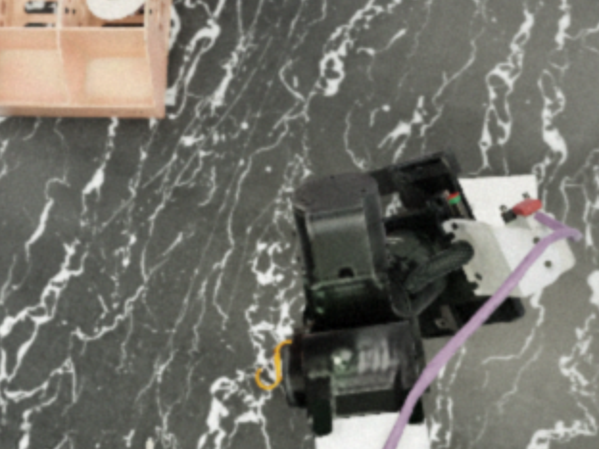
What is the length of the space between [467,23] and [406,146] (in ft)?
0.437

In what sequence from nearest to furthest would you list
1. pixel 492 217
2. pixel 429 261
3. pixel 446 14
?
pixel 429 261
pixel 492 217
pixel 446 14

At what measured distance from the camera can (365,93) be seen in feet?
3.190

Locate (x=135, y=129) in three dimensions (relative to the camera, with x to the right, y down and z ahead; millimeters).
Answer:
(-161, -93, 989)

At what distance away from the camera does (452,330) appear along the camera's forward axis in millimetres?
781

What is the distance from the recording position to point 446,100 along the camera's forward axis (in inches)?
37.96

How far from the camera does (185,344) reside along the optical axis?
959mm

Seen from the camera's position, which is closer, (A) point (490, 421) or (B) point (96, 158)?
(A) point (490, 421)

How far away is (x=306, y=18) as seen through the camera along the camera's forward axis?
987 millimetres

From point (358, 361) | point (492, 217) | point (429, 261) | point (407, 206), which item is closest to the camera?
point (358, 361)

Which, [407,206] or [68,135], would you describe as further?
[68,135]

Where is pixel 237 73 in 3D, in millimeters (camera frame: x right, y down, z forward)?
(-61, -147, 986)

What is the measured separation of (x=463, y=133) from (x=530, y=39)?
0.111 m

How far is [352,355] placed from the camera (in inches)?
23.75

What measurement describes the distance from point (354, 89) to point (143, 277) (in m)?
0.271

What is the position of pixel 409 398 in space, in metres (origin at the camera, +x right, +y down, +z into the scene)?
(0.061, 0.096, 0.568)

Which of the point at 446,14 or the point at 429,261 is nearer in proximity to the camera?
the point at 429,261

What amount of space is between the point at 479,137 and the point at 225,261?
0.266 m

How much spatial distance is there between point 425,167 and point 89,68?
41.5cm

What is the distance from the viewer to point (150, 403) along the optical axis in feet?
3.136

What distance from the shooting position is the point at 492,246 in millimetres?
691

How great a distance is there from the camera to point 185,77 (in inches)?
39.01

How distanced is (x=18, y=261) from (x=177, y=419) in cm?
21.8
